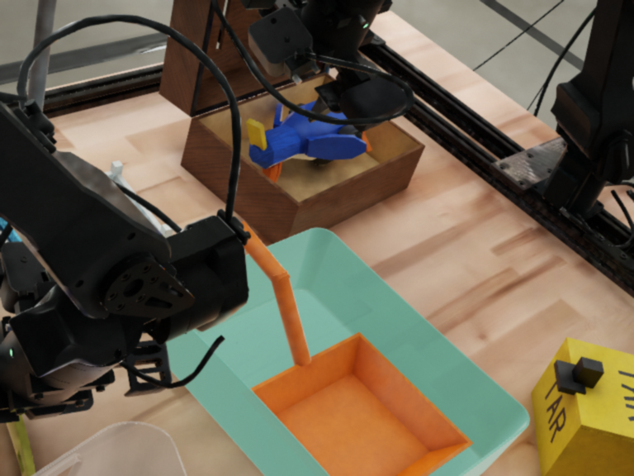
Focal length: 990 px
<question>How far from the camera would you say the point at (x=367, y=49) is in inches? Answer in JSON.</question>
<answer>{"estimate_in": 49.7}</answer>
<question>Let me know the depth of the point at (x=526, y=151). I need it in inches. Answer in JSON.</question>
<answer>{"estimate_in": 45.1}</answer>
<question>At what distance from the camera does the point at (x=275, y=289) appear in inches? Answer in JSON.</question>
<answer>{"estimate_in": 30.8}</answer>
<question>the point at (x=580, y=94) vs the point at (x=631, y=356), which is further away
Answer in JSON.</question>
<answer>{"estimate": "point at (x=580, y=94)"}</answer>
